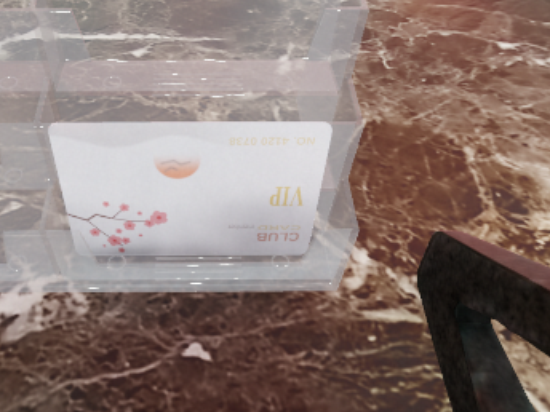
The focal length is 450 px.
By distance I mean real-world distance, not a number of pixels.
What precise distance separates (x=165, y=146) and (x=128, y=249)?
0.151ft

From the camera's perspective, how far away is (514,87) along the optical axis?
0.251 metres

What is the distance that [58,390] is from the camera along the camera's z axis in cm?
13.1

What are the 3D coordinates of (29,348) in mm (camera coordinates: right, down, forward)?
(-82, 48, 137)

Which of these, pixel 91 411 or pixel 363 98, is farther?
pixel 363 98

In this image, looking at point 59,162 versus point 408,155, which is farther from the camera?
point 408,155

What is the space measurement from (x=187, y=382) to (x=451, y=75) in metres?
0.203

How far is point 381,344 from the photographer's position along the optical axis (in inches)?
6.23

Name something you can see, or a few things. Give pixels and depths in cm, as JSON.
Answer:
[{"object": "white card", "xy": [175, 178], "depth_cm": 14.2}]

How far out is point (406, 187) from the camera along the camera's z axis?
0.661ft

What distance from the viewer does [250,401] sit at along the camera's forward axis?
0.140 meters

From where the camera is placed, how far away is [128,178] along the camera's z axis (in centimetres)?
13.9

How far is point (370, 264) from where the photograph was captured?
17.6 centimetres

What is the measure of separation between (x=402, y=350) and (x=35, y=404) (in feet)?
0.393

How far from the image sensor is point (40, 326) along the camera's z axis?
0.464ft

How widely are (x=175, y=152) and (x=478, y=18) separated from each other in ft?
0.752

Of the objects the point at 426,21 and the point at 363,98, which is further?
the point at 426,21

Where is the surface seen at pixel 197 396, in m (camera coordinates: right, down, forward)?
(-0.025, 0.060, 0.138)
